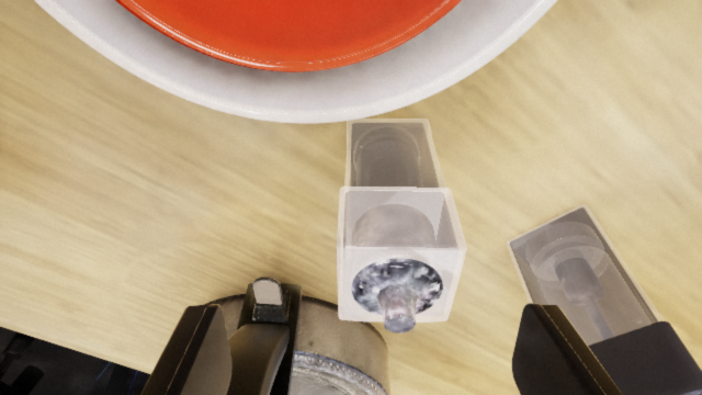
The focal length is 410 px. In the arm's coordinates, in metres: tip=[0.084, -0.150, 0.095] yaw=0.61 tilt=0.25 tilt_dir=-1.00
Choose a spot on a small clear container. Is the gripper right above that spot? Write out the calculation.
Small clear container: at (419, 256)
Spot straight below the gripper: (369, 253)
Offset right in the picture ≈ 0.014 m
Offset up in the picture ≈ -0.001 m
Picture right, in the arm's axes = (cos(yaw), sin(yaw)) = (cos(0.61), sin(0.61)) = (0.820, 0.573)
Picture up, in the arm's axes = (-sin(yaw), cos(yaw)) = (-0.573, 0.820)
Move = offset right × picture right + offset up × picture up = 0.014 × (0.820, 0.573) + (-0.001) × (-0.573, 0.820) = (0.012, 0.007) m
New position = tip + move = (0.084, -0.150) + (0.012, 0.007) = (0.096, -0.143) m
Length of the move = √(0.012² + 0.007²) = 0.014 m
Lined up (within 0.02 m)? 0.014 < 0.02, so yes
